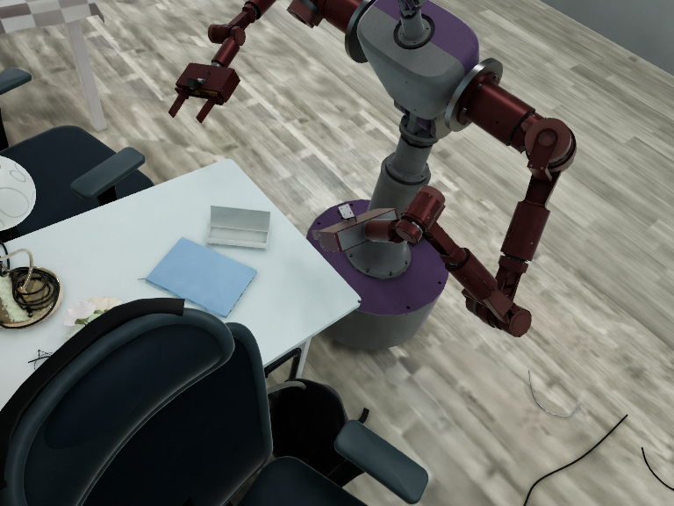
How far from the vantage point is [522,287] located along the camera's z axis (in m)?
2.280

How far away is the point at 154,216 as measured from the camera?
1.263 m

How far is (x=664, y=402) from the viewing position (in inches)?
79.19

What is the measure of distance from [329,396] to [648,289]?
1.851 m

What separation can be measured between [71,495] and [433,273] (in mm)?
1453

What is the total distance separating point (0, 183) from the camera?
0.842m

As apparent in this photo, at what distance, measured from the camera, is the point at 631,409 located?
1.968 m

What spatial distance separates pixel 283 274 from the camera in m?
1.211

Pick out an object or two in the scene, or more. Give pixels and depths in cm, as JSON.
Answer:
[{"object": "blue notebook", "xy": [218, 279], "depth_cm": 116.0}, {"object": "table lamp", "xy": [30, 304], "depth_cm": 102.3}, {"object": "glasses case", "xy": [253, 224], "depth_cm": 127.6}]

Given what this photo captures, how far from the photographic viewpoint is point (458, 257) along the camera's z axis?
3.136 ft

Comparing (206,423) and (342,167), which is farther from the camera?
(342,167)

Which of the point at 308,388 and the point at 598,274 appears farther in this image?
the point at 598,274

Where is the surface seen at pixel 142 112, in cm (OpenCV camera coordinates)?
(-104.4, -75.2, 263.9)

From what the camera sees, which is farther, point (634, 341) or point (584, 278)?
point (584, 278)

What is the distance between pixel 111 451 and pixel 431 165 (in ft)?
7.770

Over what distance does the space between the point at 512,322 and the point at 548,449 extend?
40.46 inches

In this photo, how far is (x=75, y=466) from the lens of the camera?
576 mm

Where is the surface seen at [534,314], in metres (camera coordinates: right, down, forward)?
(0.883, 0.276, 2.192)
